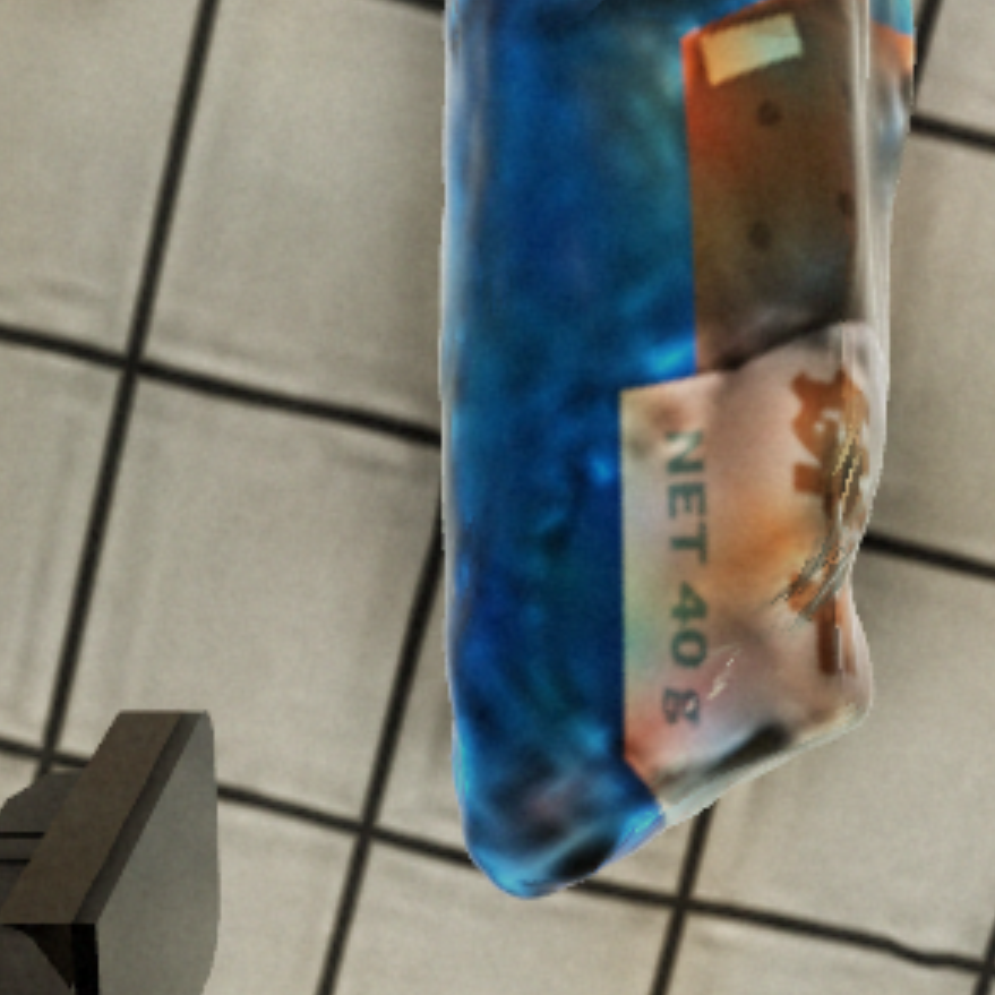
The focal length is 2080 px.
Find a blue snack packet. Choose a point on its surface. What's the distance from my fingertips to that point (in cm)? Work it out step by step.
Where the fingertips would meet: at (666, 809), depth ≈ 17.1 cm
Blue snack packet: at (660, 15), depth ≈ 18.6 cm
Ahead = object depth − fingertip depth = 18.6 − 17.1 = 1.5 cm
Right of the fingertips ≈ 0.0 cm
Down from the fingertips ≈ -6.7 cm
Distance = √(ahead² + right² + down²) = √(1.5² + 0.0² + (-6.7)²) = 6.9 cm
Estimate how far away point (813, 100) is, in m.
0.186
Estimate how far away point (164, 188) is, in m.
0.228
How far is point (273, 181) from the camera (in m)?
0.228
